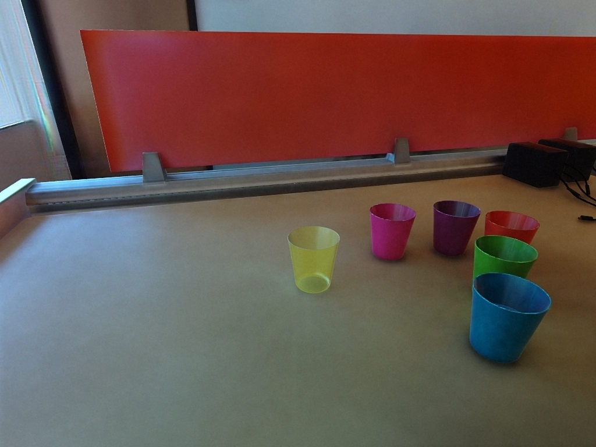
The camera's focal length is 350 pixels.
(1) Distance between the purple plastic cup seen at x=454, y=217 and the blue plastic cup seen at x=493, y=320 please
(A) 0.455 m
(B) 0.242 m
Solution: B
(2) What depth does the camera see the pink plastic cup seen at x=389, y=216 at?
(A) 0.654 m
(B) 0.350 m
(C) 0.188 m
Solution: A
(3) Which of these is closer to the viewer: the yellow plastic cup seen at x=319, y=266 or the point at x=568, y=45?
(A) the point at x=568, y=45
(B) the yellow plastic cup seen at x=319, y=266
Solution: B
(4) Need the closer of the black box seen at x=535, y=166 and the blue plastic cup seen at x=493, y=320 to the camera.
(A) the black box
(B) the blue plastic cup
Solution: B
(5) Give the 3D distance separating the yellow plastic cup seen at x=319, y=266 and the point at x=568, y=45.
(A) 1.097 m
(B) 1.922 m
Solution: A
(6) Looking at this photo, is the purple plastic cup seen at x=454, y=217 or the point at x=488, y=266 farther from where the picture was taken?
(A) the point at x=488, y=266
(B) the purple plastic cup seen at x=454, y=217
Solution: B
